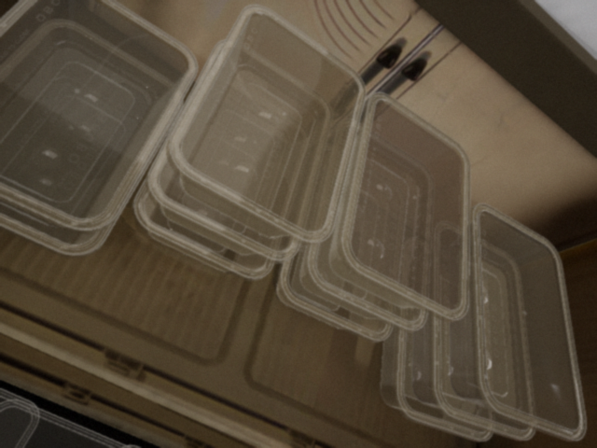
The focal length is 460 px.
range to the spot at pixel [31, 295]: 12.4 in
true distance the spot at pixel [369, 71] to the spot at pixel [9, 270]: 12.4 in
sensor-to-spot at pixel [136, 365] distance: 13.0 in
